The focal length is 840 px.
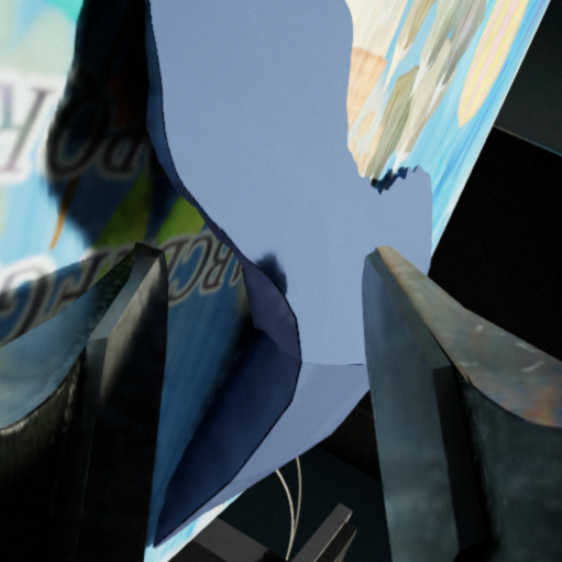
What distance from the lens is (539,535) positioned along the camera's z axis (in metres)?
0.068

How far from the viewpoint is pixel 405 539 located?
0.387 feet

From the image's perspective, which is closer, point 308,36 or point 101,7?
point 101,7

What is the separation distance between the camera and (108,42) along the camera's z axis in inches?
4.59

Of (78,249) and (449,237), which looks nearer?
(78,249)

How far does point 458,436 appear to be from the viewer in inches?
3.53

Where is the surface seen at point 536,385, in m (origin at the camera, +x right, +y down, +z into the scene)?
(0.026, 0.011, 0.084)

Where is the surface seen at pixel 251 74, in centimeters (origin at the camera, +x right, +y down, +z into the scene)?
(-0.5, -3.4, 13.7)

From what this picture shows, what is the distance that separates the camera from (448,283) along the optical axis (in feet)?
4.685

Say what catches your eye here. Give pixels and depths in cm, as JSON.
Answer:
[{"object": "blue-grey cloth", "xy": [234, 77], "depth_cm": 13.1}]

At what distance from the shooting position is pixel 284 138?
0.503 feet

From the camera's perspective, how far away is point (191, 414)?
22.8 centimetres

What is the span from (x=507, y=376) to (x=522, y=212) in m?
1.456

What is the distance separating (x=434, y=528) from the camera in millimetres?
96

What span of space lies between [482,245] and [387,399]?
1.371 meters

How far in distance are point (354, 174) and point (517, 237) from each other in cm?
130.8

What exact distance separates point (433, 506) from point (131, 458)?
43 mm

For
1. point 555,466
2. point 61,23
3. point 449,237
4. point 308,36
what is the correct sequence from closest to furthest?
point 555,466
point 61,23
point 308,36
point 449,237
